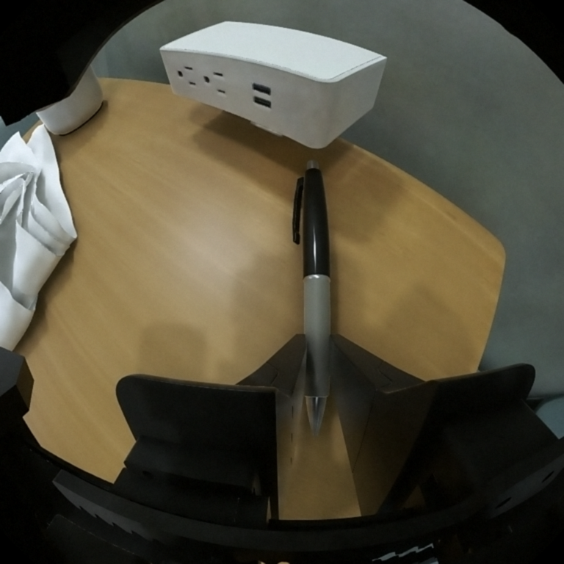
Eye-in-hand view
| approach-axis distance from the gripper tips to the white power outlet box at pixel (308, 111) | 2.5 centimeters. |
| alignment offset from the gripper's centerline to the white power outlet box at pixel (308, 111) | Left 0.2 centimeters and up 10.6 centimeters. |
